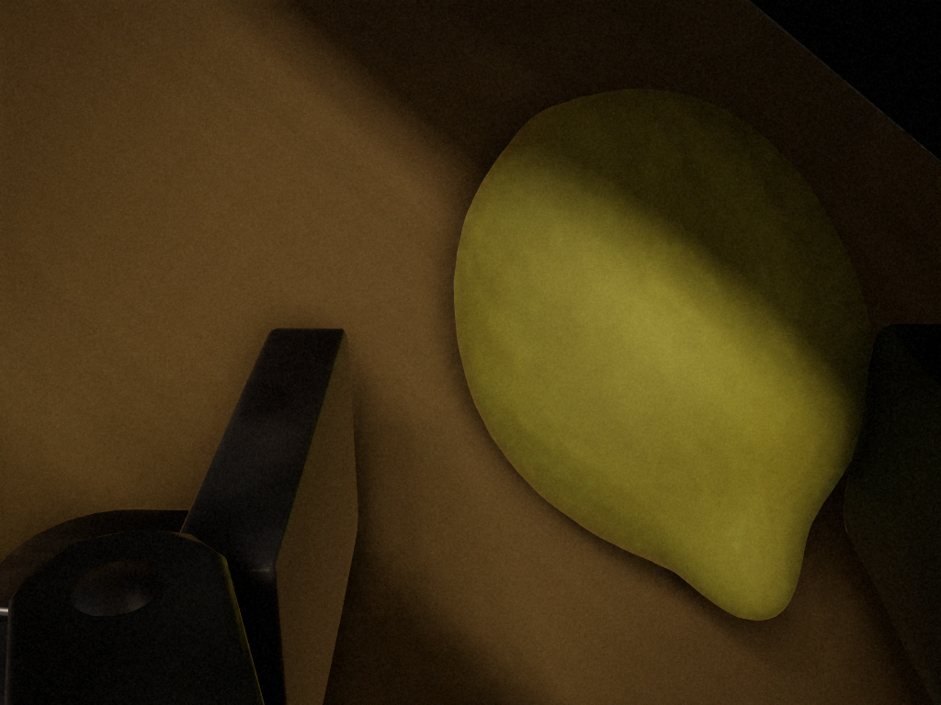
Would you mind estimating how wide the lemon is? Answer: 43 mm
